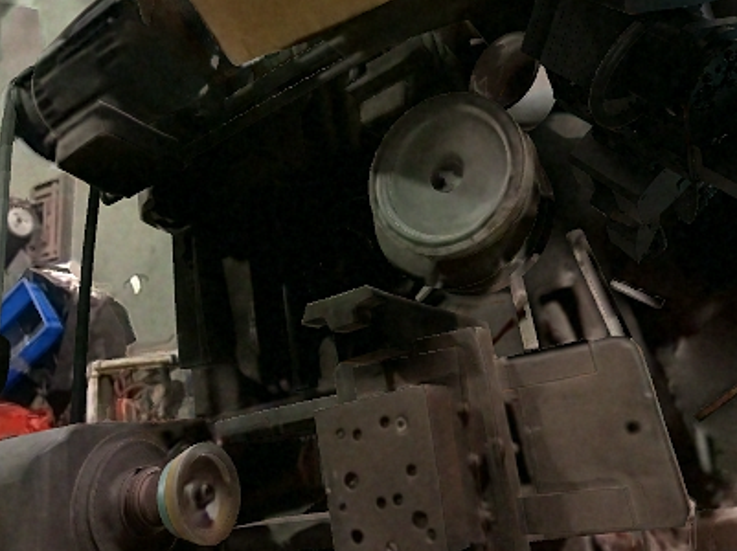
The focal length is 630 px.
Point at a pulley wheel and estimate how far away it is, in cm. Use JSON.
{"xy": [405, 195], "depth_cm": 64.4}
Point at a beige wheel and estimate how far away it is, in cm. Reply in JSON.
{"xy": [182, 491], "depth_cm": 48.5}
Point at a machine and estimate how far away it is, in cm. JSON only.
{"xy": [407, 434], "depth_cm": 44.0}
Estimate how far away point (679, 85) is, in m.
0.28
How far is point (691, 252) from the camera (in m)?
0.58
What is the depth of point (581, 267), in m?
0.62
